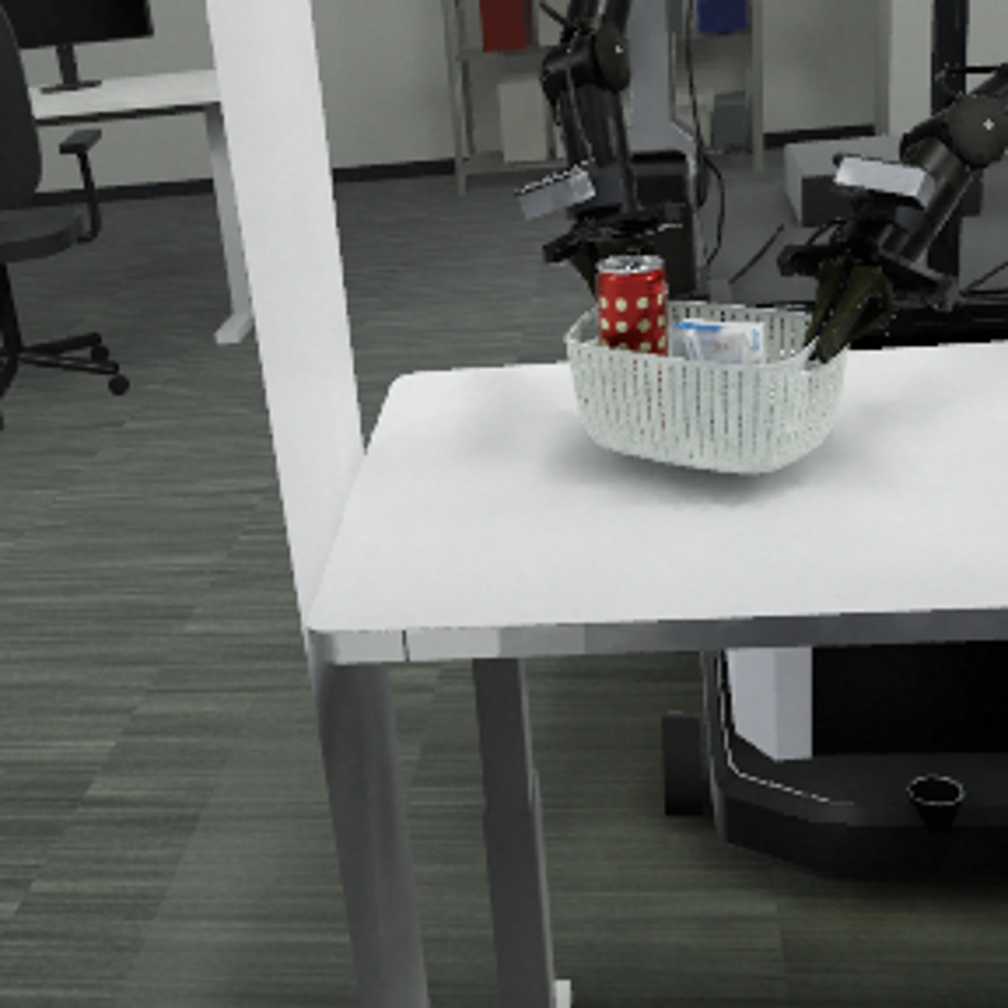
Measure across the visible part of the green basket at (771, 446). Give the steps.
Physical span ~ 21.5 cm
Opposite edges: (571, 374), (839, 398)
Span in the image = sqrt((839 - 571)**2 + (398 - 374)**2) = 269 px
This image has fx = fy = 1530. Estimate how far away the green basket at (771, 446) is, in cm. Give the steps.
Depth = focal length * physical span / span in the image = 1530 * 21.5 / 269 = 122.3 cm
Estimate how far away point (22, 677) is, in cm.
270.7
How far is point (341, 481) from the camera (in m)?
1.268
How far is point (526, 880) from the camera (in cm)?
144.5
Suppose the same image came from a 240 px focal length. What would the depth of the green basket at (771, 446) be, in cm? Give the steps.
Depth = focal length * physical span / span in the image = 240 * 21.5 / 269 = 19.2 cm
